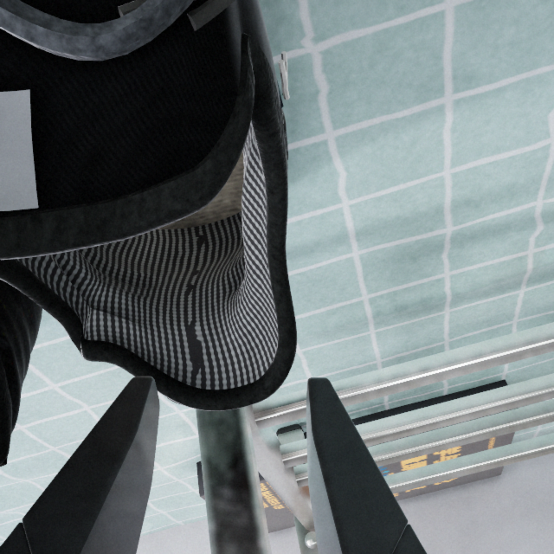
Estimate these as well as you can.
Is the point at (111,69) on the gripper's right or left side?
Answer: left
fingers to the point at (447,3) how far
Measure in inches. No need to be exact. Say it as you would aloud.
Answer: six inches
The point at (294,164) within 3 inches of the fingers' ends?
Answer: no
